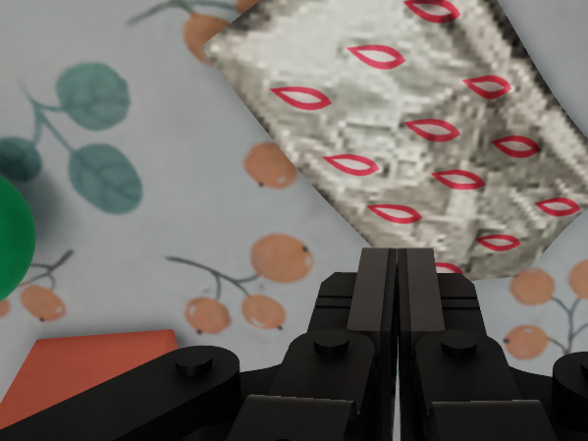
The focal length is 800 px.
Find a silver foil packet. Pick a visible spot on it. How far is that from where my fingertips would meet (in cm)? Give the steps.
Where the fingertips would meet: at (397, 310), depth ≈ 15.0 cm
Silver foil packet: at (397, 129), depth ≈ 32.4 cm
Forward = object depth − fingertip depth = 32.4 − 15.0 = 17.4 cm
Right of the fingertips ≈ 0.8 cm
Down from the fingertips ≈ -3.0 cm
Straight-line distance = √(forward² + right² + down²) = √(17.4² + 0.8² + (-3.0)²) = 17.7 cm
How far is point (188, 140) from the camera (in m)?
0.339
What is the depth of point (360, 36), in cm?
31.0
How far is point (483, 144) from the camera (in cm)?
32.5
